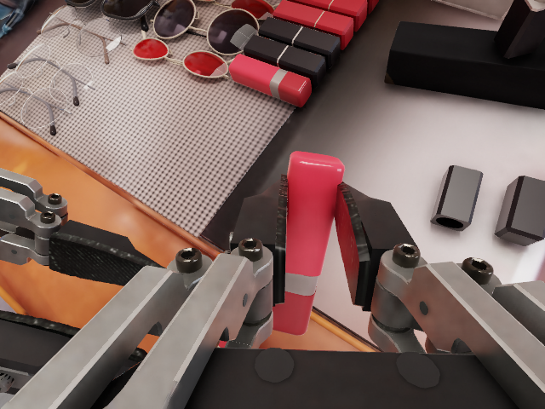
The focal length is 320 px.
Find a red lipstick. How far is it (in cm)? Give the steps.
Pixel: (296, 86)
Edge pixels: (271, 80), (310, 95)
Size in pixels = sqrt((310 - 271)**2 + (95 - 80)**2) = 42 px
Actual size ~ 3.6 cm
Depth = focal length * actual size / size in pixels = 320 * 3.6 / 42 = 27.4 cm
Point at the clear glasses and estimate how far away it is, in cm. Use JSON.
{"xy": [37, 55], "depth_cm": 37.4}
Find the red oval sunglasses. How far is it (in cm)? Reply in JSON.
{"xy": [148, 48], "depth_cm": 34.0}
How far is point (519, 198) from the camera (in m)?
0.202
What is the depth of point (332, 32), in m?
0.283
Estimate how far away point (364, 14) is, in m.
0.294
